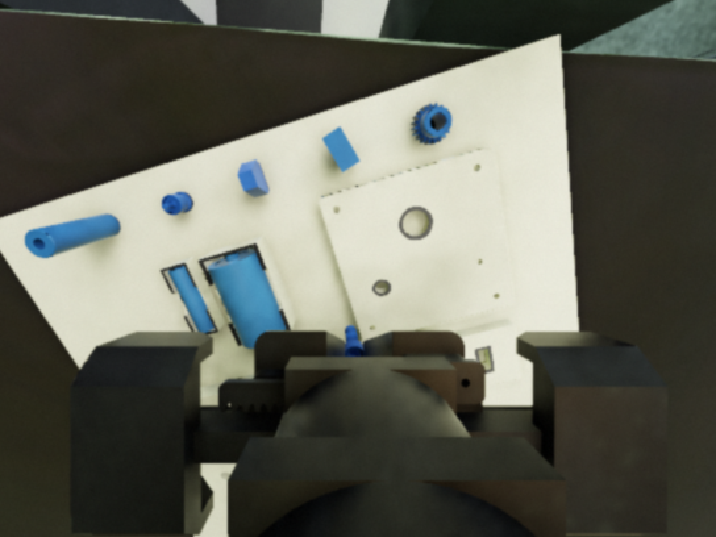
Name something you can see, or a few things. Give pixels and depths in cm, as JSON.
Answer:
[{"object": "blue toothed cylinder", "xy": [432, 136], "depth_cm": 16.7}, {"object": "thin blue cylinder", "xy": [195, 299], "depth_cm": 20.0}, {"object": "small blue block", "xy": [249, 179], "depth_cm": 16.2}, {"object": "blue large cylinder", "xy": [233, 275], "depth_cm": 17.5}]

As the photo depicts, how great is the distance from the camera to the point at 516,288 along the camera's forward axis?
22.4cm

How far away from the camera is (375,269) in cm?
20.4

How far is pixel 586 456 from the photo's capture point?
3.71 inches

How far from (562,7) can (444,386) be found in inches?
10.23

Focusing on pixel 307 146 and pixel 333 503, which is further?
pixel 307 146

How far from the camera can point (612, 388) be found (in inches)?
3.69

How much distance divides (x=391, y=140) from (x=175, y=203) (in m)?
0.140

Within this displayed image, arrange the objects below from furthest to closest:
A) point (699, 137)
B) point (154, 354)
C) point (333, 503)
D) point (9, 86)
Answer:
point (699, 137), point (9, 86), point (154, 354), point (333, 503)

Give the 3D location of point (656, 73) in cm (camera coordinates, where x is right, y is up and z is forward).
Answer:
(17.9, 12.0, 18.6)

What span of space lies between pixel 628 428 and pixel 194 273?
223mm

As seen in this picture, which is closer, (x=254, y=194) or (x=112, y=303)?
(x=254, y=194)

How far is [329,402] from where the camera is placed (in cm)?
7.0

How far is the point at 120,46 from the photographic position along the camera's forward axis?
0.162 metres

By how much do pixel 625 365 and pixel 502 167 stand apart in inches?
5.30

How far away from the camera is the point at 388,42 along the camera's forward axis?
0.171m

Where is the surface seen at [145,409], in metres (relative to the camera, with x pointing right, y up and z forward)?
(-0.063, -0.041, 0.086)

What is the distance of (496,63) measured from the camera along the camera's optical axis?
173 mm
